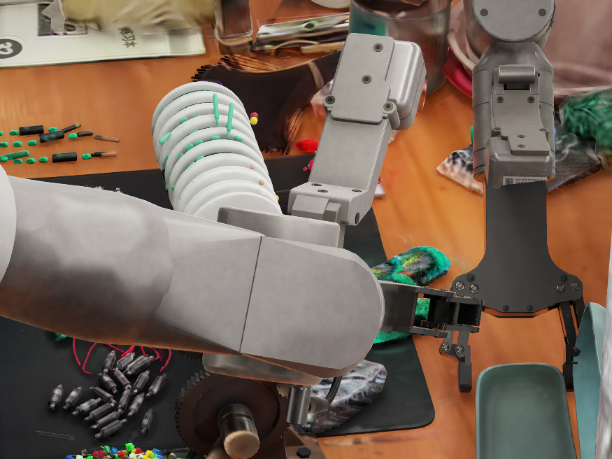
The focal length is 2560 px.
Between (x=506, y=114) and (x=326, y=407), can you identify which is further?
(x=506, y=114)

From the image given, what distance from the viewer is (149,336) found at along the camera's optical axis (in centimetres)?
111.7

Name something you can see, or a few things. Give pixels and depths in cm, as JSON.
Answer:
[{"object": "dark grey cylinders", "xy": [135, 366], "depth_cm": 177.9}, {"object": "white round discs", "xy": [234, 174], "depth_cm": 165.5}]

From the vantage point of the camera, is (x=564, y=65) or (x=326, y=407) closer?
(x=326, y=407)

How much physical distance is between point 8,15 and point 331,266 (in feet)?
3.705

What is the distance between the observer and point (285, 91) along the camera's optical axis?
2.079m

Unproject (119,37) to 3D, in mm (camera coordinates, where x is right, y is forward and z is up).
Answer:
(-160, 2188, 164)

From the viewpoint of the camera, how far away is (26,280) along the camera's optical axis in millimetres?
1080

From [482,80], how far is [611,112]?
0.776 ft

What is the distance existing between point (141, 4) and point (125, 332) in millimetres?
1065

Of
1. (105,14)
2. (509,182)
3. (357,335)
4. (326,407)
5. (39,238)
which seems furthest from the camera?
(105,14)

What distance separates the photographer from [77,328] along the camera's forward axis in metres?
1.108

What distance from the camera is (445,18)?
208.6 cm

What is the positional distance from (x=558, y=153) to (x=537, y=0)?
0.239 metres

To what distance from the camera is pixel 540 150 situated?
5.429ft

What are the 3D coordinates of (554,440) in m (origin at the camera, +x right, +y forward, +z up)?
(0.167, 1.720, -0.142)

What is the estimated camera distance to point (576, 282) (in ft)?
5.776

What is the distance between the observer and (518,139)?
5.491 feet
